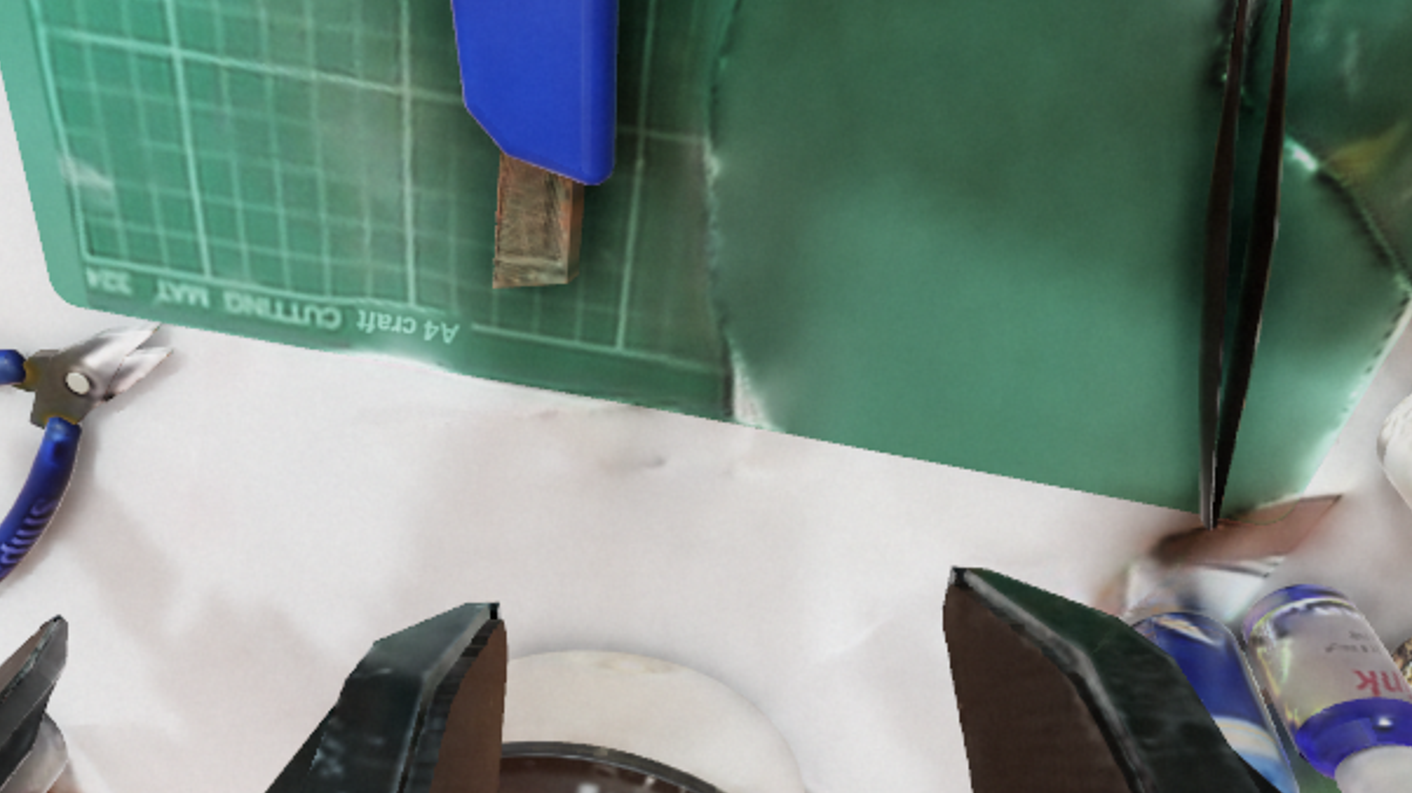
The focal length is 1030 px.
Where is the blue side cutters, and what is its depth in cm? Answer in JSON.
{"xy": [66, 392], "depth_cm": 27.0}
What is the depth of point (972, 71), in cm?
19.8
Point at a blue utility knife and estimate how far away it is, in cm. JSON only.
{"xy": [545, 62], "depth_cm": 19.1}
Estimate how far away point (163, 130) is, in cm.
22.8
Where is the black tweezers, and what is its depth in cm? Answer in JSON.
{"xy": [1211, 313], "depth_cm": 20.8}
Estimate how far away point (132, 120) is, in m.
0.23
